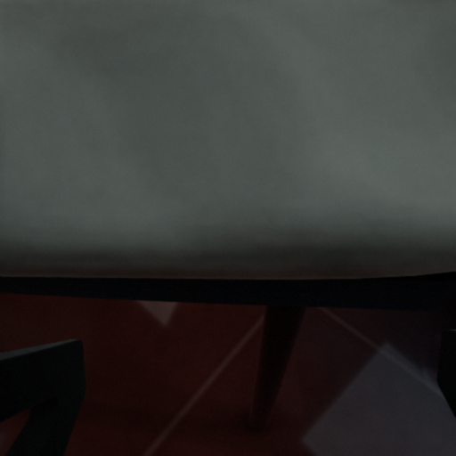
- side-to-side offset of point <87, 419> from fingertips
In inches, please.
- About 6.5 in left.
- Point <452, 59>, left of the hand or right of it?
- Right, that's it.
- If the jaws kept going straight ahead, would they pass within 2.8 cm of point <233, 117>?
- No.
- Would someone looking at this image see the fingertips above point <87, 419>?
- Yes.
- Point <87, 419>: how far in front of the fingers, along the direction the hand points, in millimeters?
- Roughly 295 mm ahead of the tips.
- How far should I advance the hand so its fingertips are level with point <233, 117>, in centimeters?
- 0.7 cm from the fingertips.
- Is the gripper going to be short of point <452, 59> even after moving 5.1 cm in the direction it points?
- No.
